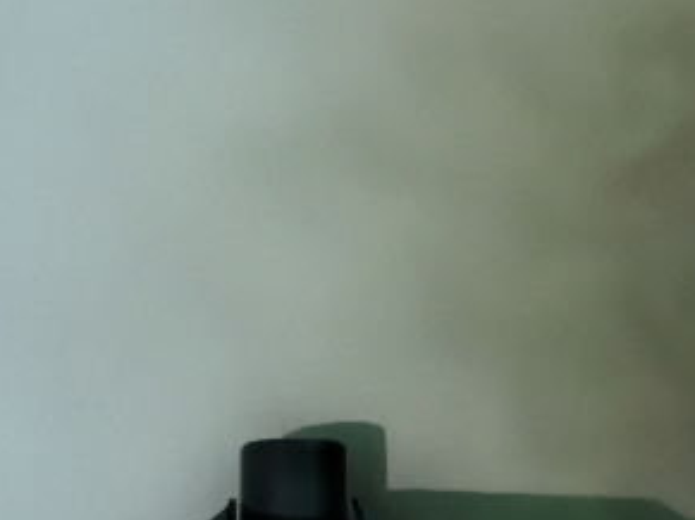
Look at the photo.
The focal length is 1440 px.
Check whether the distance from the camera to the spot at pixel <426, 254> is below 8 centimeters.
No.
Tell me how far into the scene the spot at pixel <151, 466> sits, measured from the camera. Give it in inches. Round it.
Roughly 6 inches.
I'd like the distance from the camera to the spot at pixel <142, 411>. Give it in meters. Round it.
Somewhere near 0.15 meters.
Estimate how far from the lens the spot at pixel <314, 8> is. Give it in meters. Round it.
It's 0.16 meters away.
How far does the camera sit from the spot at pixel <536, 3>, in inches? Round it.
About 6 inches from the camera.
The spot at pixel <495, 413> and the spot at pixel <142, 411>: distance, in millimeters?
Roughly 37 millimeters in a straight line.
